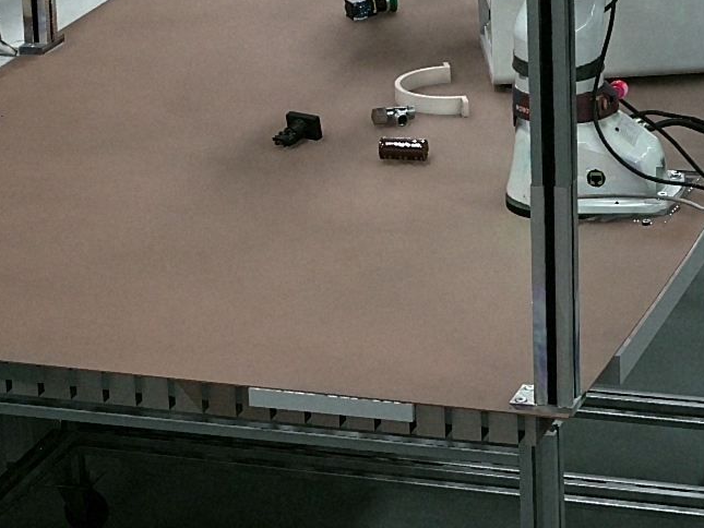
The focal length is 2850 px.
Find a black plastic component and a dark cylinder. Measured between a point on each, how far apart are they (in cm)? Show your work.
Black plastic component: pixel (307, 128), depth ≈ 388.9 cm
Dark cylinder: pixel (410, 150), depth ≈ 377.3 cm
Difference in the image plane ≈ 14.3 cm
Depth difference = 388.9 - 377.3 = 11.6 cm
Total distance = √(difference in the image plane² + depth difference²) = √(14.3² + 11.6²) = 18.4 cm
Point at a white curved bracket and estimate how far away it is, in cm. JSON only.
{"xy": [424, 79], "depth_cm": 411.3}
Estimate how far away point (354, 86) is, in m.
4.129
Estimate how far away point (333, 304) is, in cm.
329.8
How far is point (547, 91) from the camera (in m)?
2.860
